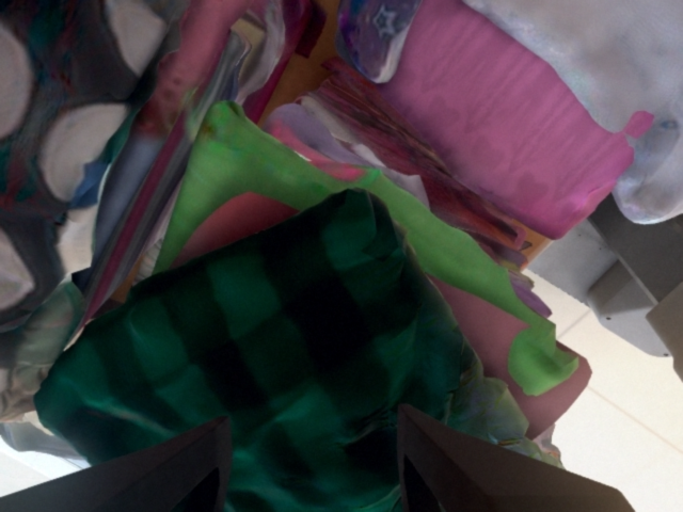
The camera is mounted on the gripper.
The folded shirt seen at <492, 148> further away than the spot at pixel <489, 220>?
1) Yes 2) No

2) No

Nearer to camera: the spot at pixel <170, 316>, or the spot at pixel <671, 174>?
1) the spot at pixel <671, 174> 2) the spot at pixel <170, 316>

2) the spot at pixel <170, 316>

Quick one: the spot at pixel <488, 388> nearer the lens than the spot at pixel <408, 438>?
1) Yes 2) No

2) No

